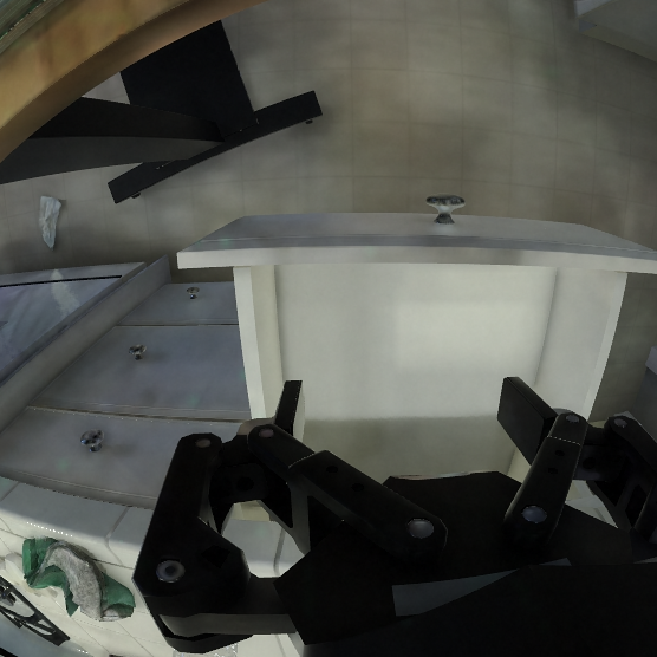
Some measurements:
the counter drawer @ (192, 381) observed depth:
55.0 centimetres.
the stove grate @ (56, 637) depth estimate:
46.3 centimetres.
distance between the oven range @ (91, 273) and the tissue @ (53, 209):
41.1 centimetres.
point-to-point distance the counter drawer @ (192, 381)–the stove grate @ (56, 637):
62.9 centimetres.
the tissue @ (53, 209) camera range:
103.1 centimetres.
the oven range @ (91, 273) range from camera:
88.2 centimetres.
